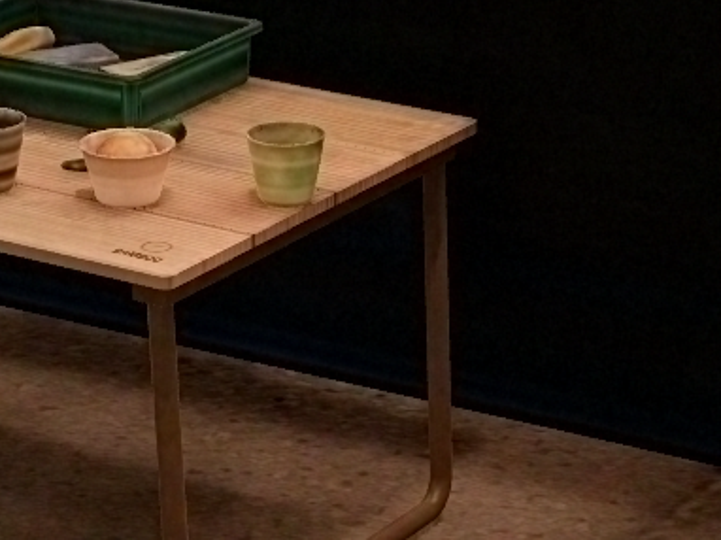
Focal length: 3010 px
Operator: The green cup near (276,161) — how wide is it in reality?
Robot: approx. 0.2 feet
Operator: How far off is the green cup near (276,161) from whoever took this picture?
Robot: approx. 9.7 feet
